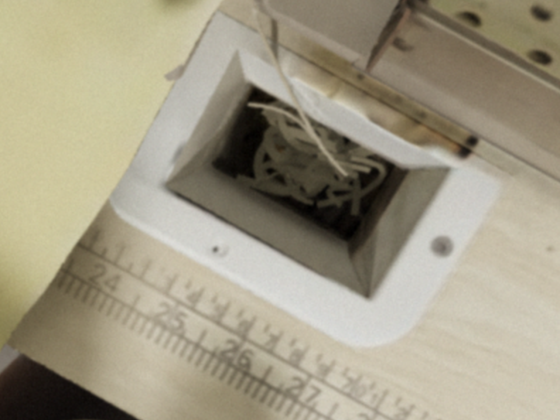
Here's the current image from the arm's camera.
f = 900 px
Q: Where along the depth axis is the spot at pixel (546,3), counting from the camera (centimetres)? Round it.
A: About 17 centimetres.
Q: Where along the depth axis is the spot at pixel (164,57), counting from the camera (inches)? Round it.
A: About 8 inches.
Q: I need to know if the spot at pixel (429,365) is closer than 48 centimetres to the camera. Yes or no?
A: Yes.
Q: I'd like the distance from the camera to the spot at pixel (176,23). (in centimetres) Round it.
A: About 19 centimetres.
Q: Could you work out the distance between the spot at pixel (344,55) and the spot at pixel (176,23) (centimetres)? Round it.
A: About 10 centimetres.
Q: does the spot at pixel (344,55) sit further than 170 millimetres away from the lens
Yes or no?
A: Yes.
